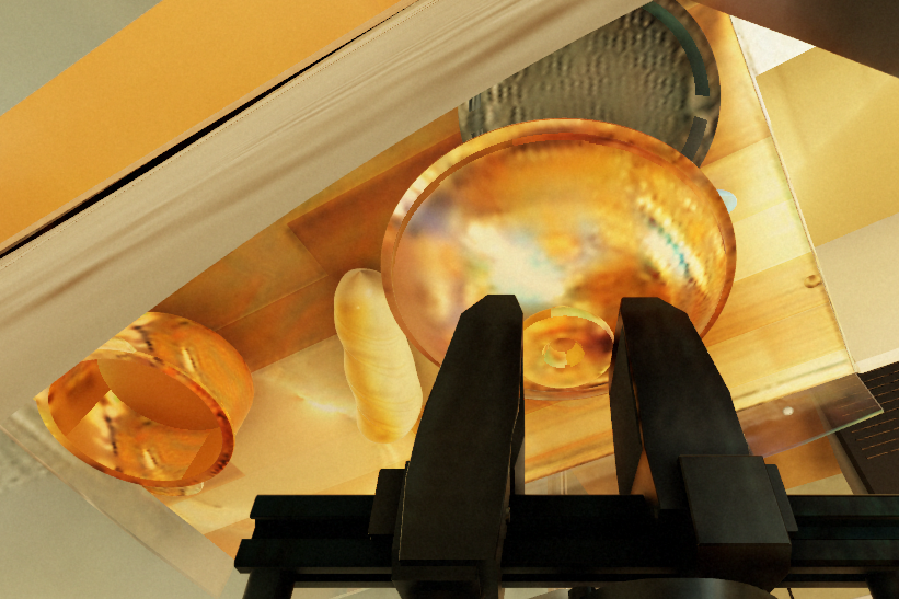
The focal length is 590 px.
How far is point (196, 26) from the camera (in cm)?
22.0
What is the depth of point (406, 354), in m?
0.280
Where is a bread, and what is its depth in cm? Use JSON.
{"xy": [393, 404], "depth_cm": 27.8}
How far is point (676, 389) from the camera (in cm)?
9.4
